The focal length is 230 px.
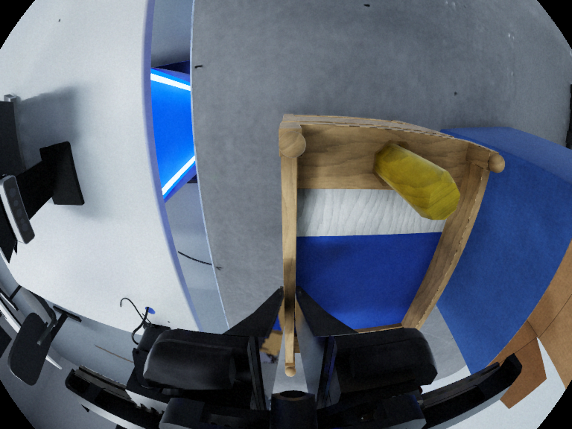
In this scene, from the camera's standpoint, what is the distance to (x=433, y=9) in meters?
0.120

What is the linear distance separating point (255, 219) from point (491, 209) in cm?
21.9

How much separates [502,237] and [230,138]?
24.3 centimetres

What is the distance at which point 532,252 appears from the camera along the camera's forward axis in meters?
0.085

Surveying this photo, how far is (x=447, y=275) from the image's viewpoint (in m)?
0.112

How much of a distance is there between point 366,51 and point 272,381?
23.7 cm

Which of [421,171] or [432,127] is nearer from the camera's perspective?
[421,171]

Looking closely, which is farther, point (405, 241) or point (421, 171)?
point (405, 241)

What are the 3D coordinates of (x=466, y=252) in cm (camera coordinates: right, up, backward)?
(17.7, -3.8, -17.1)

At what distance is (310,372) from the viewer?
0.260 ft

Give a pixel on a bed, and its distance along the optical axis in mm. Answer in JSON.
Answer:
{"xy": [436, 195], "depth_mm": 59}

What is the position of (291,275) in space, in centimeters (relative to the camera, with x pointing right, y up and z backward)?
(0.3, -2.9, -10.7)

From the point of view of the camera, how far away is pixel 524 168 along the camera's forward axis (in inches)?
3.38

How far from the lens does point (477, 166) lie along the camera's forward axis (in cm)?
8.4

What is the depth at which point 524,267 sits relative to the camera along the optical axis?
9.3 centimetres

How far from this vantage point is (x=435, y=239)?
0.394 ft

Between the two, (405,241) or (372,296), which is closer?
(405,241)

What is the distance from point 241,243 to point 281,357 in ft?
0.892
